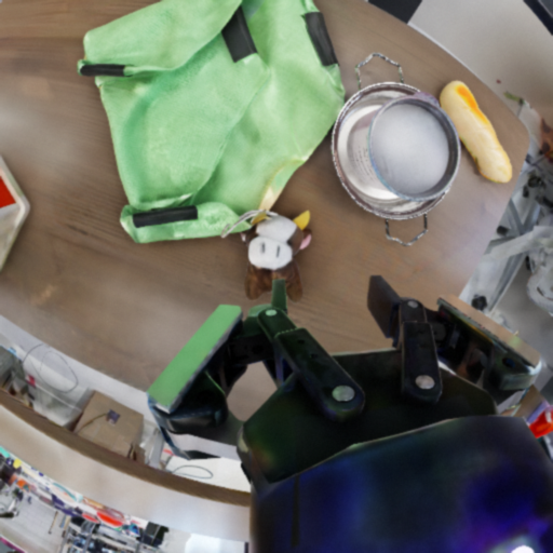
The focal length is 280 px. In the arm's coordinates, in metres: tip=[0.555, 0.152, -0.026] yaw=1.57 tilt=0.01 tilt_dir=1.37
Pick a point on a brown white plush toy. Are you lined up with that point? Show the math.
Brown white plush toy: at (274, 231)
Spot straight below the gripper: (312, 257)
Offset right in the image ≈ -0.030 m
Offset up in the image ≈ 0.029 m
Image right, in the arm's axes = (cos(yaw), sin(yaw)) = (cos(1.57), sin(1.57)) = (0.001, 1.000)
Image up, in the arm's axes = (-sin(yaw), cos(yaw)) = (-1.000, 0.001)
Move = offset right * image right + offset up * image up = -0.030 * (0.001, 1.000) + 0.029 * (-1.000, 0.001) = (-0.029, -0.030) m
Goal = tip + move = (0.555, 0.152) + (-0.029, -0.030) = (0.526, 0.122) m
Length of the move = sqrt((-0.029)^2 + (-0.030)^2) = 0.042 m
Lined up (within 0.02 m)? 0.042 >= 0.02, so no
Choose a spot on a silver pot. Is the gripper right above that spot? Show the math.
Silver pot: at (352, 110)
Spot straight below the gripper: (312, 257)
Offset right in the image ≈ 0.033 m
Offset up in the image ≈ 0.117 m
Image right, in the arm's axes = (cos(yaw), sin(yaw)) = (cos(1.57), sin(1.57)) = (0.001, 1.000)
Image up, in the arm's axes = (-sin(yaw), cos(yaw)) = (-1.000, 0.001)
Move = offset right * image right + offset up * image up = 0.033 * (0.001, 1.000) + 0.117 * (-1.000, 0.001) = (-0.117, 0.033) m
Goal = tip + move = (0.555, 0.152) + (-0.117, 0.033) = (0.438, 0.185) m
Length of the move = sqrt((-0.117)^2 + 0.033^2) = 0.122 m
Lined up (within 0.02 m)? 0.122 >= 0.02, so no
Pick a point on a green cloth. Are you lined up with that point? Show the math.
Green cloth: at (190, 171)
Spot straight below the gripper: (312, 257)
Offset right in the image ≈ -0.091 m
Offset up in the image ≈ 0.075 m
Image right, in the arm's axes = (cos(yaw), sin(yaw)) = (cos(1.57), sin(1.57)) = (0.001, 1.000)
Image up, in the arm's axes = (-sin(yaw), cos(yaw)) = (-1.000, 0.001)
Move = offset right * image right + offset up * image up = -0.091 * (0.001, 1.000) + 0.075 * (-1.000, 0.001) = (-0.075, -0.091) m
Goal = tip + move = (0.555, 0.152) + (-0.075, -0.091) = (0.480, 0.061) m
Length of the move = sqrt((-0.075)^2 + (-0.091)^2) = 0.118 m
Lined up (within 0.02 m)? 0.118 >= 0.02, so no
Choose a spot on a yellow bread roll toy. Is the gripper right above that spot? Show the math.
Yellow bread roll toy: at (482, 139)
Spot straight below the gripper: (312, 257)
Offset right in the image ≈ 0.142 m
Offset up in the image ≈ 0.106 m
Image right, in the arm's axes = (cos(yaw), sin(yaw)) = (cos(1.57), sin(1.57)) = (0.001, 1.000)
Image up, in the arm's axes = (-sin(yaw), cos(yaw)) = (-1.000, 0.001)
Move = offset right * image right + offset up * image up = 0.142 * (0.001, 1.000) + 0.106 * (-1.000, 0.001) = (-0.106, 0.142) m
Goal = tip + move = (0.555, 0.152) + (-0.106, 0.142) = (0.449, 0.294) m
Length of the move = sqrt((-0.106)^2 + 0.142^2) = 0.177 m
Lined up (within 0.02 m)? 0.177 >= 0.02, so no
